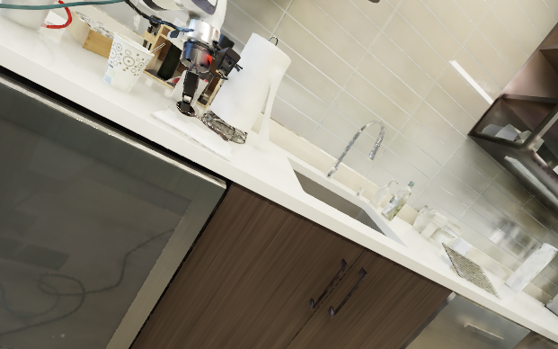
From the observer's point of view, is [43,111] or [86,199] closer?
[43,111]

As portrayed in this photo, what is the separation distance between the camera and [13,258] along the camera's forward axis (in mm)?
653

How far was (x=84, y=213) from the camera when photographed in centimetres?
63.4

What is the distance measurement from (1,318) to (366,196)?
1.443m

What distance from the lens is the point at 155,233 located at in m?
0.676

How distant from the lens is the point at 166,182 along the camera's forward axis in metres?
0.629

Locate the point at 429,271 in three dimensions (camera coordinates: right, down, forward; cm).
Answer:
(56.8, 36.1, 92.2)

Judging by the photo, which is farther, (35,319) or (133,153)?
(35,319)

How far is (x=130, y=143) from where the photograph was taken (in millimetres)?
589

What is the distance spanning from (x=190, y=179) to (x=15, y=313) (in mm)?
565

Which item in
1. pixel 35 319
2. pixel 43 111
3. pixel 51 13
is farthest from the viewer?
pixel 51 13

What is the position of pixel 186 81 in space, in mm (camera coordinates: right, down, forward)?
(-224, -230, 662)

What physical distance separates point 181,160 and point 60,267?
0.389 m

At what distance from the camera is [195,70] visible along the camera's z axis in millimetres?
671

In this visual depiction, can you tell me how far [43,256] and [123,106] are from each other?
15.98 inches

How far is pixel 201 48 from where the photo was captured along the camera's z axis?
2.247 ft

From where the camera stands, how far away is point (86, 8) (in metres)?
1.018
